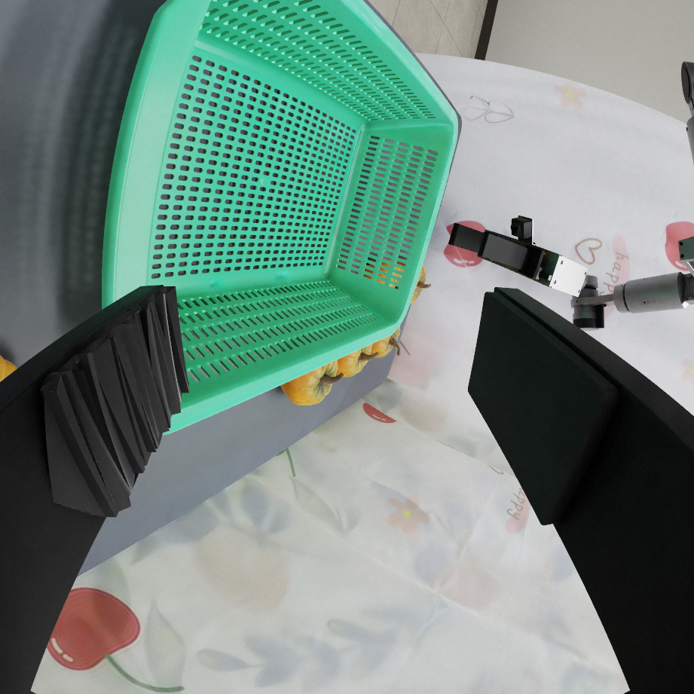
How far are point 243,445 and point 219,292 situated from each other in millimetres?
223

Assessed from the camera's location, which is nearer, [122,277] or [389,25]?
[122,277]

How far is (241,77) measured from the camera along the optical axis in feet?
0.705

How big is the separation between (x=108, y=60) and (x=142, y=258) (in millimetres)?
144

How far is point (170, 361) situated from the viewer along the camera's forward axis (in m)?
0.076

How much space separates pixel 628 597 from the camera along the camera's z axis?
1.16 inches

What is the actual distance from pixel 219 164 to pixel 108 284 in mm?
168

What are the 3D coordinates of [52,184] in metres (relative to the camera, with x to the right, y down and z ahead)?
(-0.167, -0.093, 0.146)

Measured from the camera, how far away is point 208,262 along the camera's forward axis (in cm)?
28.0

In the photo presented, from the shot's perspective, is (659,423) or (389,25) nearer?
(659,423)

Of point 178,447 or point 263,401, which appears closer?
point 178,447

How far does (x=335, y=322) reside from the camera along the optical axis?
13.52 inches

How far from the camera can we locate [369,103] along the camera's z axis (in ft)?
0.993

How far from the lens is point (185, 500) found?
14.52 inches

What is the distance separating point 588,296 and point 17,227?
0.706 metres

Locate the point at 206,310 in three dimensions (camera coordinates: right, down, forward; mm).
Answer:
(-105, -27, 261)

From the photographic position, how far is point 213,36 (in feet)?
0.559

